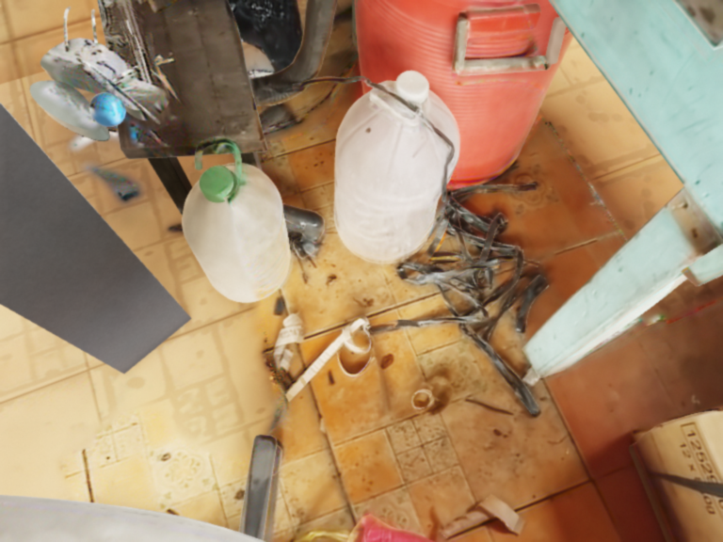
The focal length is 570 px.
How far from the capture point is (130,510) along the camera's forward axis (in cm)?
29.5

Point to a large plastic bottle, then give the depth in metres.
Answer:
(252, 267), 0.833 metres

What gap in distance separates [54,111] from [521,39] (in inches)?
23.89

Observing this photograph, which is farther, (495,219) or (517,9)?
(495,219)

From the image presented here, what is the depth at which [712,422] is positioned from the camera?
0.728m

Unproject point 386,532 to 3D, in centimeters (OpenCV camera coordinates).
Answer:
(3.2, 33.3, 72.5)

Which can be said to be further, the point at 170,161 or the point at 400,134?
the point at 170,161

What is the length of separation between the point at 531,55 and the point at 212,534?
0.729 m

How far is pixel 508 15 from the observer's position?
69.0 centimetres

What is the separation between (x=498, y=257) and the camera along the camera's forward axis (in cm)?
101.0

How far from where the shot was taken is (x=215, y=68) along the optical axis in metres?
0.798

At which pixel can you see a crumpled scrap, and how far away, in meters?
[294,326], 0.958 meters

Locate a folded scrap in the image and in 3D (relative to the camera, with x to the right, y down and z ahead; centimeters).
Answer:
[499,506], at (20.8, 35.6, 85.8)

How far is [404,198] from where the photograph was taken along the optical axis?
31.25 inches

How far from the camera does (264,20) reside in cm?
92.7

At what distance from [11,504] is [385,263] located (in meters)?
0.777

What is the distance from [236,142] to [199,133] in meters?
0.051

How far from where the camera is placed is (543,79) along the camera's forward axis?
0.869 m

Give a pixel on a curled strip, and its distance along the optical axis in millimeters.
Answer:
(342, 338), 948 millimeters

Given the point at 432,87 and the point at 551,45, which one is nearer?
the point at 551,45

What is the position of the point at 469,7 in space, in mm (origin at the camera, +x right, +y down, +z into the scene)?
(132, -323, 698)
